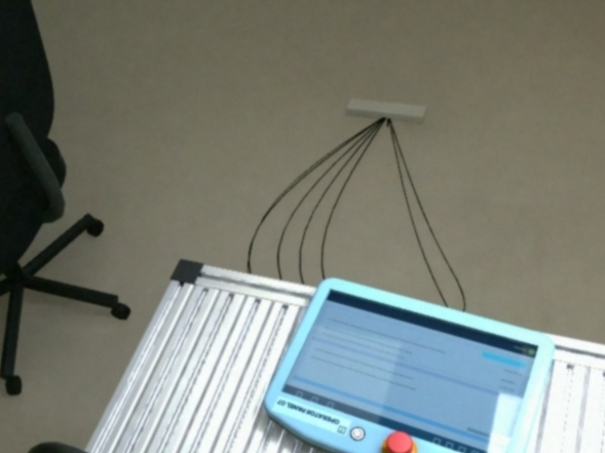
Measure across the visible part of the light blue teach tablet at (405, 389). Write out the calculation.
Actual size ≈ 29.9 cm
Opposite edges: (283, 355), (534, 425)
Apparent size = √((534 - 283)² + (425 - 355)²) = 261 px
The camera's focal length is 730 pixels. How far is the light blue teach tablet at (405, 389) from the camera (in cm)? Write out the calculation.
Depth = focal length · actual size / apparent size = 730 · 29.9 / 261 = 83.6 cm
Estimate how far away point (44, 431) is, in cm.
196.3
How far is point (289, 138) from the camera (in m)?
2.467
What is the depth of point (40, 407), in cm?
201.2
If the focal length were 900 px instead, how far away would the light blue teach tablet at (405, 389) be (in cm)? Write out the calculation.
Depth = focal length · actual size / apparent size = 900 · 29.9 / 261 = 103.1 cm
